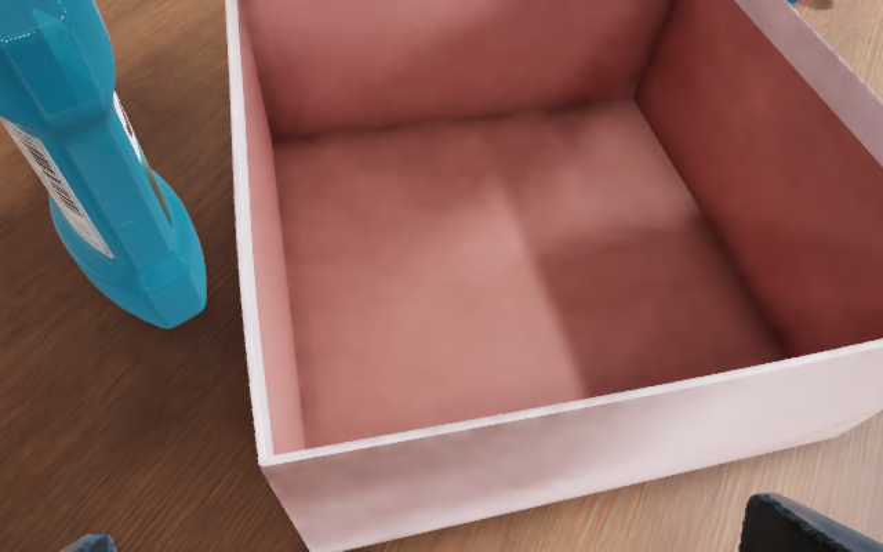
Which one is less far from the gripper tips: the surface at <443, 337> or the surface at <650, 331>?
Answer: the surface at <443, 337>
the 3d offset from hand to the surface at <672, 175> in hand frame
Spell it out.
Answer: right by five inches, up by zero inches and forward by eight inches
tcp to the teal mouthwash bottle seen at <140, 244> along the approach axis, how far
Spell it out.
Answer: five inches
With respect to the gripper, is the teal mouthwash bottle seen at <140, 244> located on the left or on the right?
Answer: left
